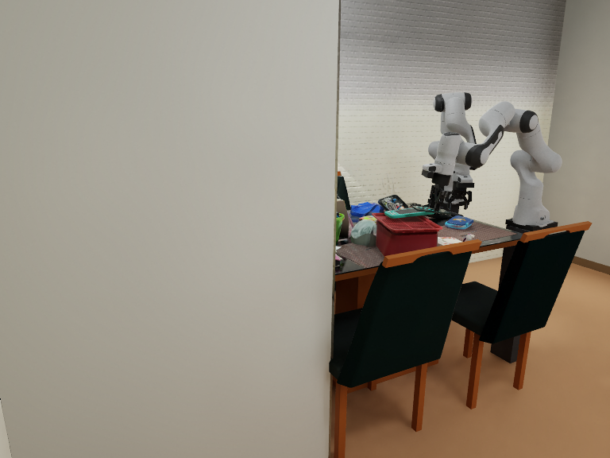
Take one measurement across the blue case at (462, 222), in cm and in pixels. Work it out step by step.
Physical size: about 12.2 cm
Opposite edges: (448, 221), (471, 224)
Apparent size = sqrt((471 - 448)^2 + (224 - 221)^2) = 23 px
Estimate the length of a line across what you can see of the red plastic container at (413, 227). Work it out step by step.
Physical size: about 26.0 cm
Opposite edges: (380, 222), (440, 226)
Apparent size = sqrt((440 - 380)^2 + (226 - 222)^2) = 60 px
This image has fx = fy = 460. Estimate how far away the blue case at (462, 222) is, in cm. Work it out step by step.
Distance from the camera = focal length * physical size / apparent size = 460 * 12.2 / 23 = 244.0 cm
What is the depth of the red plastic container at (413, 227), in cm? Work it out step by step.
Distance from the camera = focal length * physical size / apparent size = 460 * 26.0 / 60 = 199.3 cm
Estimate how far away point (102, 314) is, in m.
1.353
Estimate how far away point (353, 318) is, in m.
2.150
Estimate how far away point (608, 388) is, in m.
2.407
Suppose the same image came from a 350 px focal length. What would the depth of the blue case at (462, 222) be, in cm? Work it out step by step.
Distance from the camera = focal length * physical size / apparent size = 350 * 12.2 / 23 = 185.7 cm
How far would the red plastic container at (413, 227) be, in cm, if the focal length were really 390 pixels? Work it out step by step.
Distance from the camera = focal length * physical size / apparent size = 390 * 26.0 / 60 = 169.0 cm
